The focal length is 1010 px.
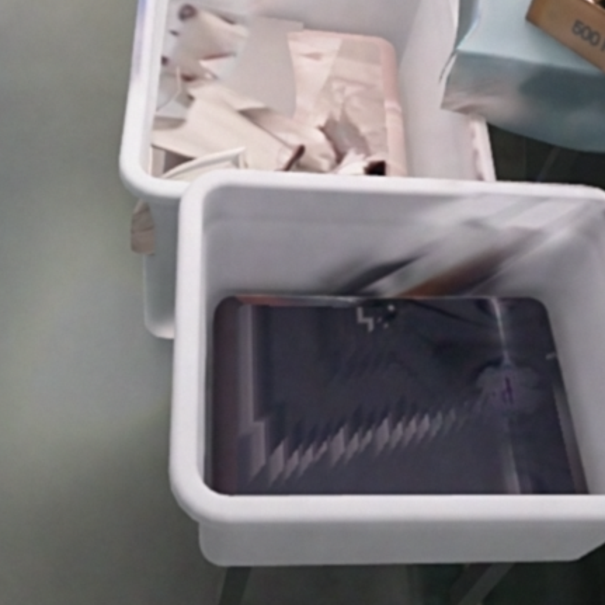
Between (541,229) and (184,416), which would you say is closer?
(184,416)

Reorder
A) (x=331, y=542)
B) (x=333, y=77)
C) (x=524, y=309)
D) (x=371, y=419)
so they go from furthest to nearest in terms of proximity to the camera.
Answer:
(x=333, y=77) > (x=524, y=309) > (x=371, y=419) > (x=331, y=542)

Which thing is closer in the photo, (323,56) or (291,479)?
(291,479)

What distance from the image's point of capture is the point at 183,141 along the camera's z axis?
1.91 m

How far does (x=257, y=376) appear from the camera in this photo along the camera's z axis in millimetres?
1661

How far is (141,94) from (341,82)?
0.58 metres

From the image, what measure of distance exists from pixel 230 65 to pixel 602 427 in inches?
43.07

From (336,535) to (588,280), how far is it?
0.61 metres

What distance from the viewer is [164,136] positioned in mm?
1903

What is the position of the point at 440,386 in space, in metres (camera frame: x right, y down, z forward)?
(0.226, 0.136, 1.697)

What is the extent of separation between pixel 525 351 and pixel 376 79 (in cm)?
78.8

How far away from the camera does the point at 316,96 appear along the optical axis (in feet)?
7.17

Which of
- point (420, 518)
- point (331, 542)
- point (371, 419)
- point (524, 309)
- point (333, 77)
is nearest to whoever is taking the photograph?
point (420, 518)

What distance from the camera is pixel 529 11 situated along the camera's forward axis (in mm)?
1767

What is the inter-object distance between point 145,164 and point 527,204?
26.71 inches

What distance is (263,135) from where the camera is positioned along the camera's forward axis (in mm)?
2072

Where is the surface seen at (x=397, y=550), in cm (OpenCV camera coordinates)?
(14.3, 36.5, 157.9)

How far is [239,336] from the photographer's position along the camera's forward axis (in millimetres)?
1695

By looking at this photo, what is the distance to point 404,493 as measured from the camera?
1593mm

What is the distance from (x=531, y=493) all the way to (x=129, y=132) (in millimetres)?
887

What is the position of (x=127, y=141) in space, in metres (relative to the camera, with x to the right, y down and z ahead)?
(-0.304, -0.278, 1.734)

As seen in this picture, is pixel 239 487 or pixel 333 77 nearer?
pixel 239 487

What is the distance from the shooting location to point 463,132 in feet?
6.23
